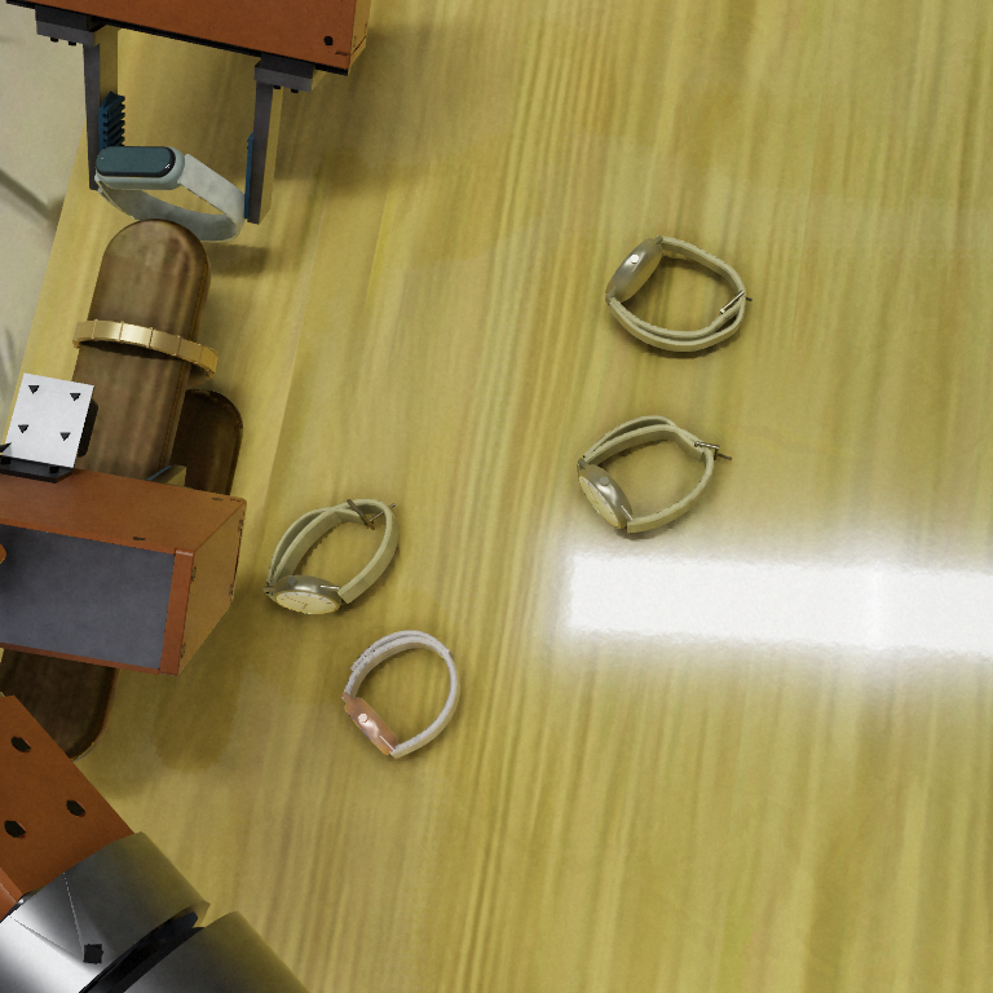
Input: How wide does the hand have to open to take the beige band watch at 641,256? Tell me briefly.
Output: Maybe 6.1 centimeters.
Input: Quick check: the white band watch at 365,722 wider than 2 centimeters? Answer yes or no.
Output: Yes
Input: The white band watch at 365,722 is how far from the light grey band watch at 142,166? Tell me briefly.
Output: I'd say 27.2 centimeters.
Input: depth from camera for the light grey band watch at 142,166
Tell me briefly.
Output: It's 53.6 centimeters away.
Input: What is the distance between the beige band watch at 641,256 and the gold watch at 123,334, measured point to point? Tell me briefly.
Output: Roughly 23.8 centimeters in a straight line.
